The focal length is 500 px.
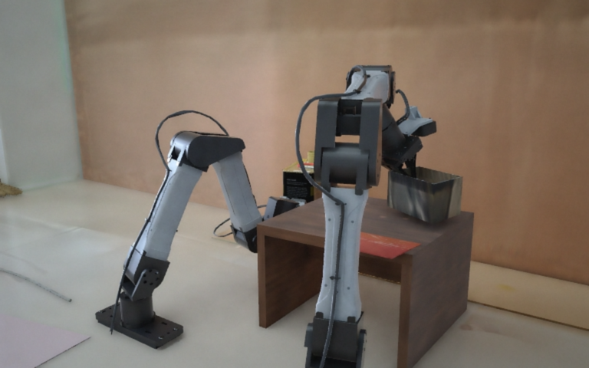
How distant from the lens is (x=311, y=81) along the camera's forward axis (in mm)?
1527

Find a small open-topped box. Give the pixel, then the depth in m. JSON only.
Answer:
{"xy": [422, 196], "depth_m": 0.939}

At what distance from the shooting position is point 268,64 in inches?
63.26

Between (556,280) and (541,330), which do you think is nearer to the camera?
(541,330)

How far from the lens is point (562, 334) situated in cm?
99.8

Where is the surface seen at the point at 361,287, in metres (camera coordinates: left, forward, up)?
(-0.160, 1.206, -0.248)

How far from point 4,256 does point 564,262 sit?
1480 millimetres

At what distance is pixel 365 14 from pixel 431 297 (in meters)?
0.820

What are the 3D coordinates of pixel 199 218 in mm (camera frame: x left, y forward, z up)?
(326, 1735, -120)

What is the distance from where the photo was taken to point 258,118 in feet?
5.491

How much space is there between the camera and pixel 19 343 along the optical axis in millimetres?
973

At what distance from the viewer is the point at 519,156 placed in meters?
1.235

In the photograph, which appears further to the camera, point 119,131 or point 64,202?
point 119,131

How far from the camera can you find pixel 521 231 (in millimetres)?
1268

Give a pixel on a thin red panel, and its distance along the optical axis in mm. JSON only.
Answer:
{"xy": [370, 244], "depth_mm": 865}

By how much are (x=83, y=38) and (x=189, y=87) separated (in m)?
0.639

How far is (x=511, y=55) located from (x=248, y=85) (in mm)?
816

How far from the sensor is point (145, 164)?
6.737ft

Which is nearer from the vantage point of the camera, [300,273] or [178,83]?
[300,273]
